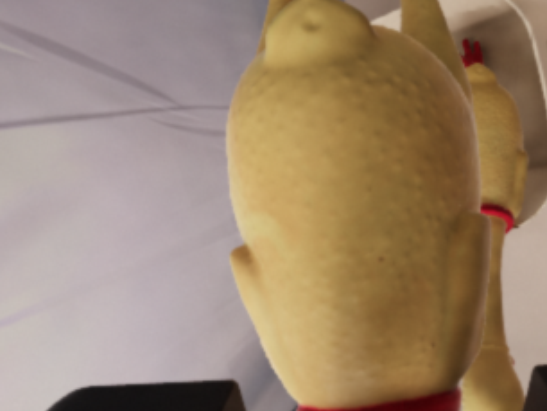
Input: Quick check: how far is the yellow rubber chicken at (350, 115) from pixel (332, 76)? Use centimetres.
Output: 1.1 centimetres
Input: What's the camera's distance to the yellow rubber chicken at (350, 115)? Use centimetres.
Output: 10.3 centimetres
Input: How far does the camera sit from pixel (332, 76)? Use centimetres.
Output: 10.5 centimetres
